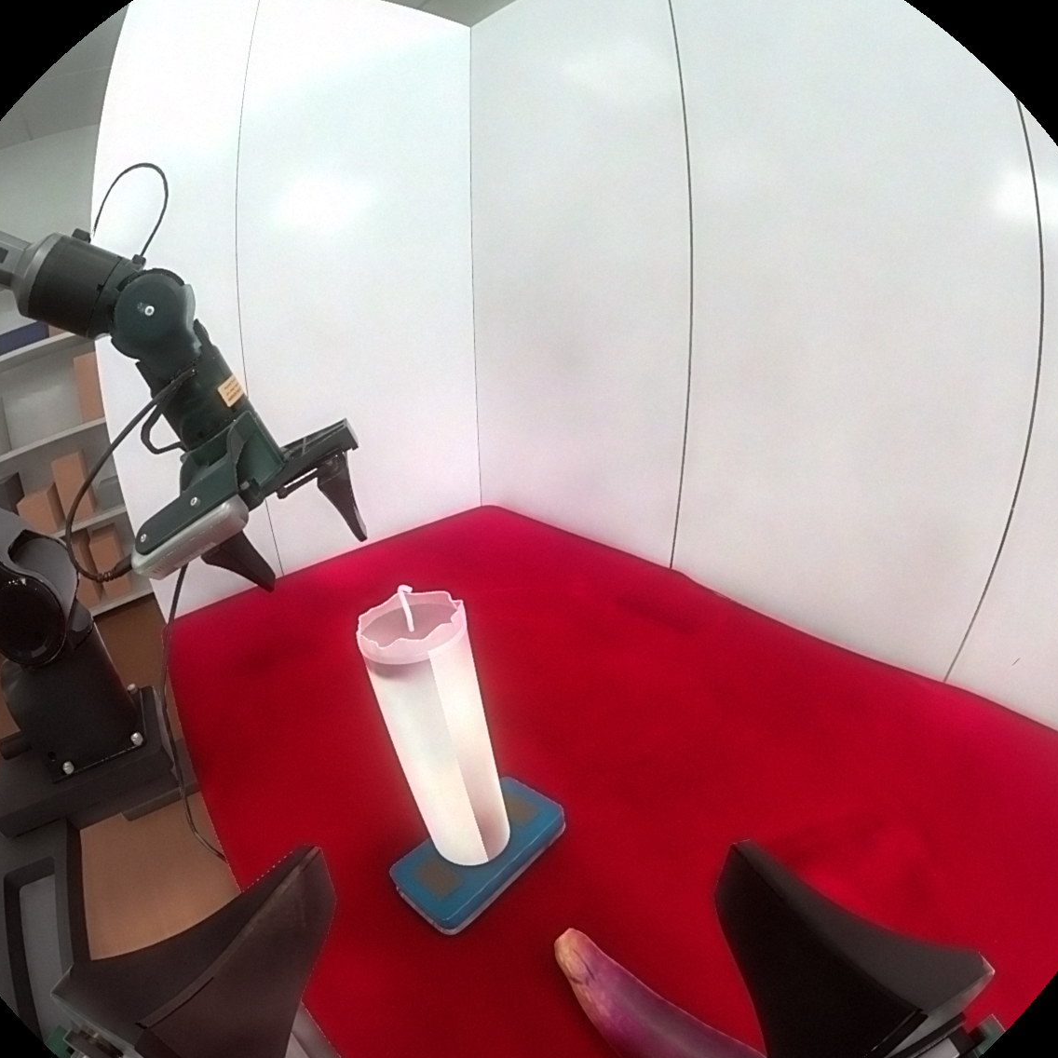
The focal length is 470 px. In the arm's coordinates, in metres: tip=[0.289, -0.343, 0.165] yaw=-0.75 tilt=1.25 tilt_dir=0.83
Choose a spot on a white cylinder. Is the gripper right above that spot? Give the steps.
White cylinder: pixel (402, 637)
Going straight down, the gripper lands at: (529, 1000)
Offset right in the picture ≈ -0.051 m
Offset up in the picture ≈ 0.111 m
Picture right, in the arm's axes = (cos(yaw), sin(yaw)) = (cos(-0.75), sin(-0.75)) = (0.732, -0.682)
Picture up, in the arm's axes = (-sin(yaw), cos(yaw)) = (0.682, 0.732)
Move = offset right · picture right + offset up · picture up = -0.051 · (0.732, -0.682) + 0.111 · (0.682, 0.732) = (0.038, 0.116) m
Target = tip + move = (0.289, -0.343) + (0.038, 0.116) = (0.327, -0.227) m
Length of the move = √(0.038² + 0.116²) = 0.122 m
Lined up (within 0.02 m)? 0.122 ≥ 0.02, so no
